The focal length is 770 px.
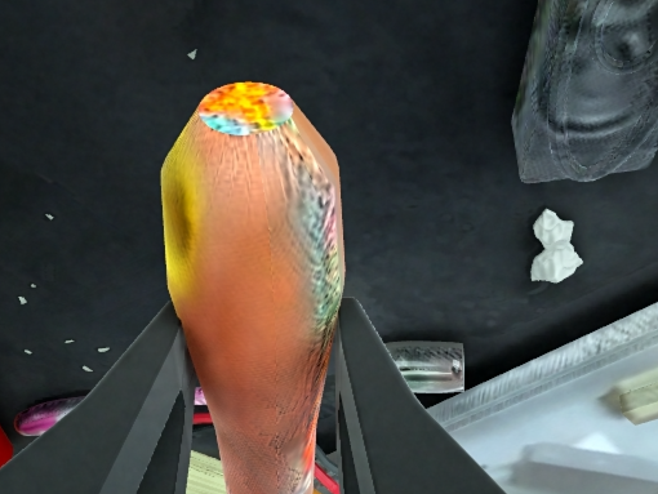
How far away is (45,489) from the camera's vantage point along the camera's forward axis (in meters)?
0.08

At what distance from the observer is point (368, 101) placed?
18.9 cm

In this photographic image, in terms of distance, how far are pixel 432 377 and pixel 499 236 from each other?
0.194ft

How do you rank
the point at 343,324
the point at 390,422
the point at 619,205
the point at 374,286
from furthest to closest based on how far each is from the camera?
the point at 374,286
the point at 619,205
the point at 343,324
the point at 390,422

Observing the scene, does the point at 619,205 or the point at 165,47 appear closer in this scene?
the point at 165,47

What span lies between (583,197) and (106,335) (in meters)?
0.17

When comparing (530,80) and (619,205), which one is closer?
(530,80)

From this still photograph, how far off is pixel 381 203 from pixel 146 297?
0.09m

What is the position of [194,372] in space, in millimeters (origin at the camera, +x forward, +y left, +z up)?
(127, 22, -21)

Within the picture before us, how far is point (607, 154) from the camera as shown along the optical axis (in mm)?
166

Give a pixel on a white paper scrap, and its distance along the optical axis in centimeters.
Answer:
(552,262), 22.8 centimeters

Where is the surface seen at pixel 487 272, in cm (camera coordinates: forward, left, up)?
(24.1, -4.9, -0.8)

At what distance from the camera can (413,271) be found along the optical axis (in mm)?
243

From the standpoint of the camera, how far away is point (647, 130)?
15.7cm

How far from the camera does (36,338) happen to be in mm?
288

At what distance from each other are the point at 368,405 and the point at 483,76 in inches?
4.39

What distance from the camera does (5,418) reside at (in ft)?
1.13

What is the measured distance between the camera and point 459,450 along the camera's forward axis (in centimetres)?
8.3
